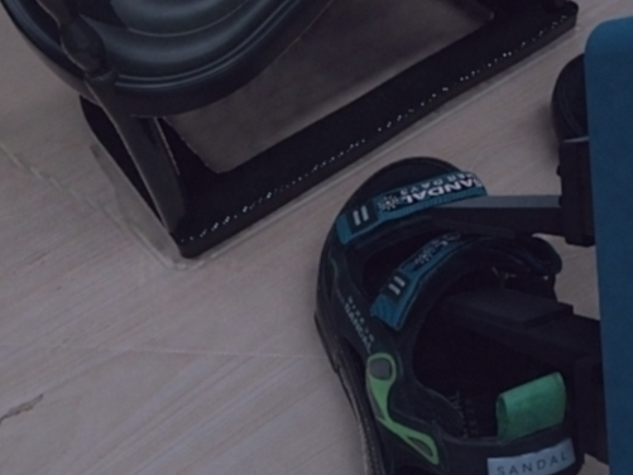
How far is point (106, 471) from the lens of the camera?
310 millimetres

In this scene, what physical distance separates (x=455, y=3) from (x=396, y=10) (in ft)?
0.12

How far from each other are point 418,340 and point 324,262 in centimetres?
5.5

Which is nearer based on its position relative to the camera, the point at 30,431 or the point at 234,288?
the point at 30,431

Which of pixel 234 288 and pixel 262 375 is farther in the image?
pixel 234 288

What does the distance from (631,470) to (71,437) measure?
22.9cm

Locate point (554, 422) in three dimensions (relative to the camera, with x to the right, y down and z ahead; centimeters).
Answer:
(6.7, 5.2, 21.0)

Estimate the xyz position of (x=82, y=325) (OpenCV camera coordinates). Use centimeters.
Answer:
(-10.9, 4.1, 35.7)

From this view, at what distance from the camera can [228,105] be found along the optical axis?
0.44 m

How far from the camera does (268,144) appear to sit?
41.3cm

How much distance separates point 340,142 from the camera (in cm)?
38.8

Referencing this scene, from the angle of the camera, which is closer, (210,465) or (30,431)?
(210,465)

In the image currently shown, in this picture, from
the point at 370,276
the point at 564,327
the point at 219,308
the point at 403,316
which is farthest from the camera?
the point at 219,308

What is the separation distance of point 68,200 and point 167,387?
13.5cm

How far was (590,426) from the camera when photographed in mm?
200

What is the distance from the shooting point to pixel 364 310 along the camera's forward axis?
0.28 meters

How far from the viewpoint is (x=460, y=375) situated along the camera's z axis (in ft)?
0.94

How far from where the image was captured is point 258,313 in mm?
346

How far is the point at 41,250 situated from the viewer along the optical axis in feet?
1.28

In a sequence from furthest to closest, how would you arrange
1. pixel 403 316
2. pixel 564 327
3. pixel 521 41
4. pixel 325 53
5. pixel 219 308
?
pixel 325 53 > pixel 521 41 > pixel 219 308 > pixel 403 316 > pixel 564 327

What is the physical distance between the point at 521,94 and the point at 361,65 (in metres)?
0.09

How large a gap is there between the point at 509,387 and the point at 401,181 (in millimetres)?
113

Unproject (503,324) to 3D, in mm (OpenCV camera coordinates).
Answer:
(59, 27, 237)
